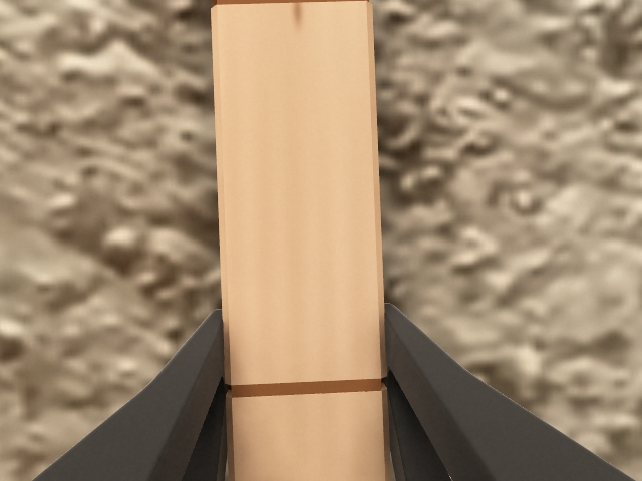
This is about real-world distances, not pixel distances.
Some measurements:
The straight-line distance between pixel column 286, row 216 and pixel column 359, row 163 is 1.9 cm.
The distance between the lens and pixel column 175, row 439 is 6.4 cm.
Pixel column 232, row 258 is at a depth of 10.0 cm.
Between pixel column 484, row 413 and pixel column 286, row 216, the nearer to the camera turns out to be pixel column 484, row 413.
